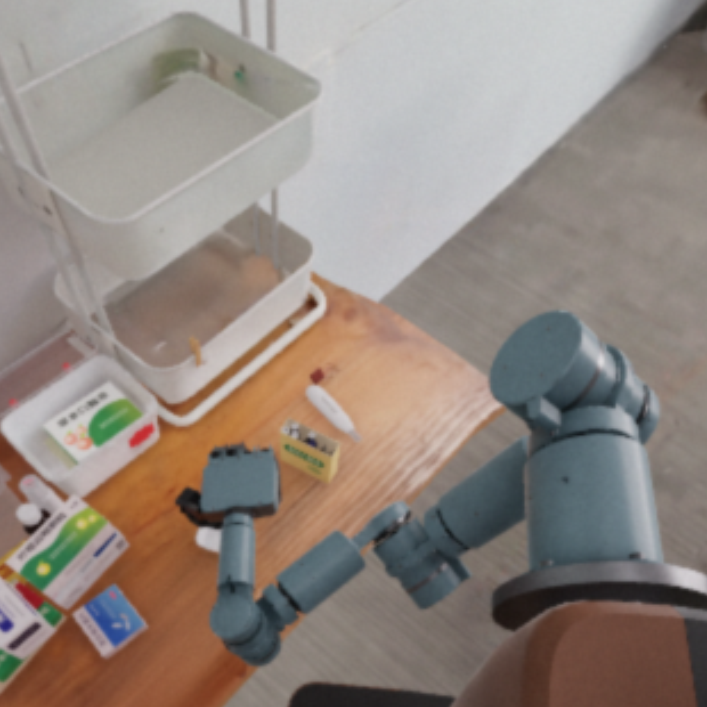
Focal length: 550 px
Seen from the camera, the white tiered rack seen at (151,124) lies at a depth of 40 inches.
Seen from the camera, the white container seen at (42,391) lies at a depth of 36 inches.
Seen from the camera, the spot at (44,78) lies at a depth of 36 inches.
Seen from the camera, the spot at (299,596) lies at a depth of 25 inches.
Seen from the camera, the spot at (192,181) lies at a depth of 32 inches.
